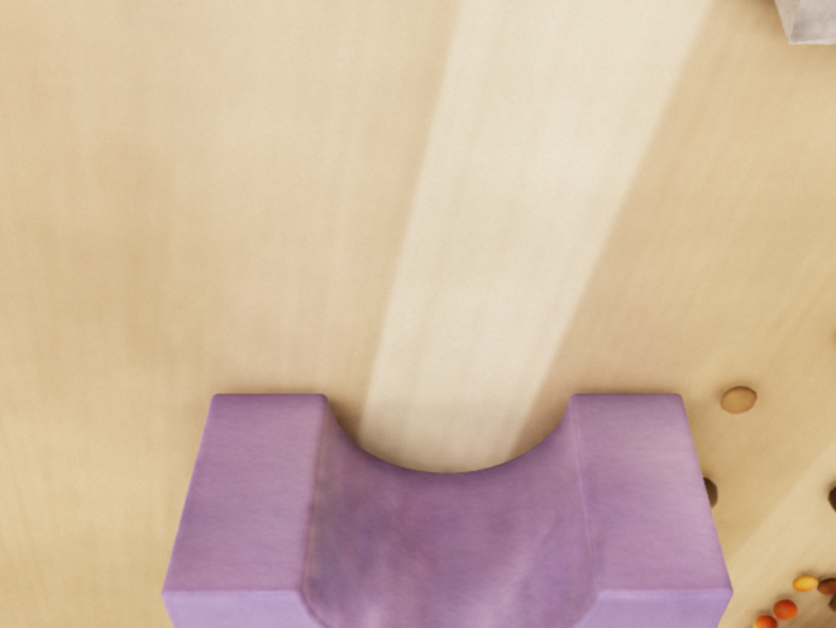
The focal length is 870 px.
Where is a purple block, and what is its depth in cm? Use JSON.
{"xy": [452, 585], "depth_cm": 13.7}
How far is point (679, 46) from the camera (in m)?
0.10
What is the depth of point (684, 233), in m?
0.12
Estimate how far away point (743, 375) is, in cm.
13.6
